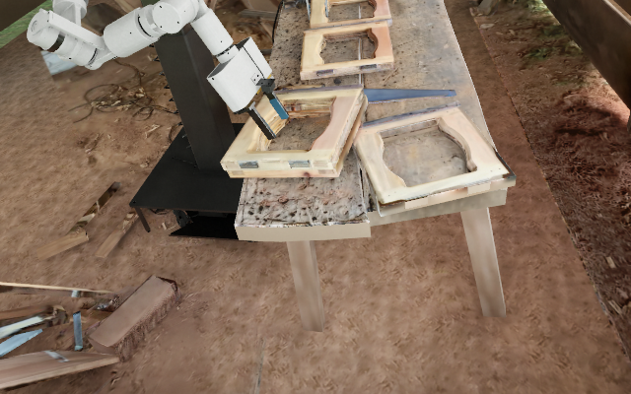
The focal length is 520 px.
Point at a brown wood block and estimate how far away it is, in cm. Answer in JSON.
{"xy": [145, 316], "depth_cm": 185.2}
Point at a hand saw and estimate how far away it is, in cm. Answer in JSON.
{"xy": [405, 94], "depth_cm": 145.6}
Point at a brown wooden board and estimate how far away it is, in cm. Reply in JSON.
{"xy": [43, 362], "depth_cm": 163.1}
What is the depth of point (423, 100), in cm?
142.3
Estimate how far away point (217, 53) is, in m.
1.06
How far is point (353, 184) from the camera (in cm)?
120.3
